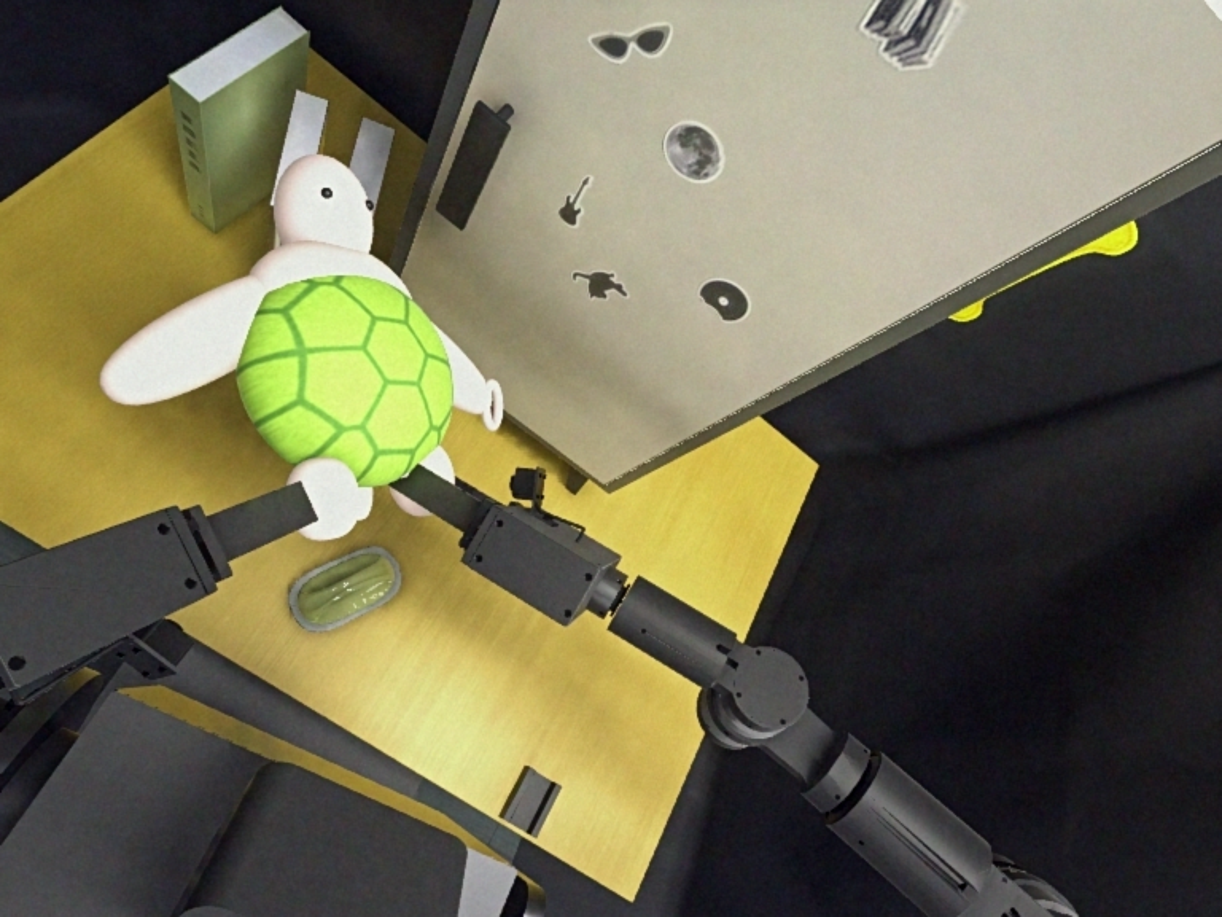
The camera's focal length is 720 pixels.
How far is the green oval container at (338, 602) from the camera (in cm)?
93.6
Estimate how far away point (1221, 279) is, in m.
0.968
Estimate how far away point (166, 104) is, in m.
1.027
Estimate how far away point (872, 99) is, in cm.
43.0
